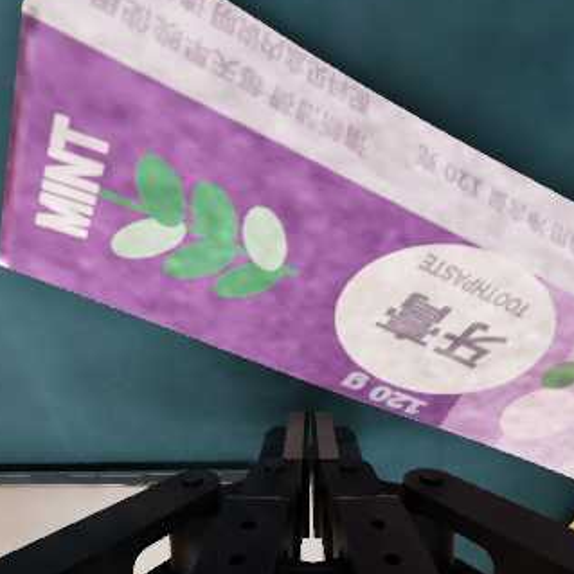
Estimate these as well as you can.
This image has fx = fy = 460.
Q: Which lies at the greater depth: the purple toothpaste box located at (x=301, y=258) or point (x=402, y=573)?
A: the purple toothpaste box located at (x=301, y=258)
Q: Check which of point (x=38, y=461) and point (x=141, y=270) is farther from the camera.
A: point (x=38, y=461)
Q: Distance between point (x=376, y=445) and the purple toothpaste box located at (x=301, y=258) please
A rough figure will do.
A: 9 centimeters
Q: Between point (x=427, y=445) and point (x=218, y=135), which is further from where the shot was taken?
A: point (x=427, y=445)
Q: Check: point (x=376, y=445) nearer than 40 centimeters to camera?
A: yes
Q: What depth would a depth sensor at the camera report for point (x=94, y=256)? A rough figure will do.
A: 11 centimeters
